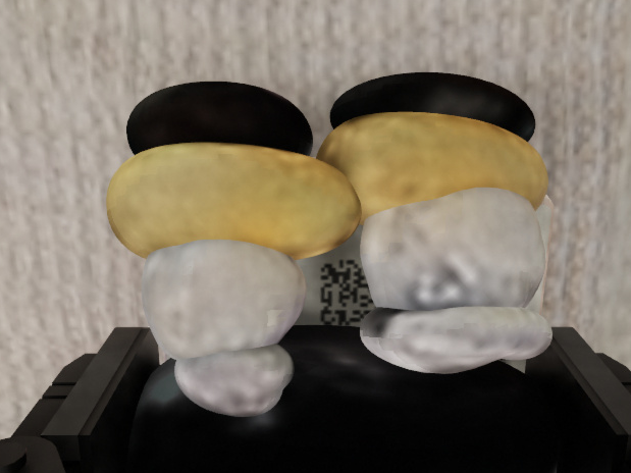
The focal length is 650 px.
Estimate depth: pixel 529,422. Approximately 10.5 cm.
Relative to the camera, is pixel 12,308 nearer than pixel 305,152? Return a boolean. False
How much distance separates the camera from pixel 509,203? Roughly 9.7 cm.
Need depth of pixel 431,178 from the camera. 9.7 cm.
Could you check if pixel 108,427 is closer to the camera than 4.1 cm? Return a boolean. False
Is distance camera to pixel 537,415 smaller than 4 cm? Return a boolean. False
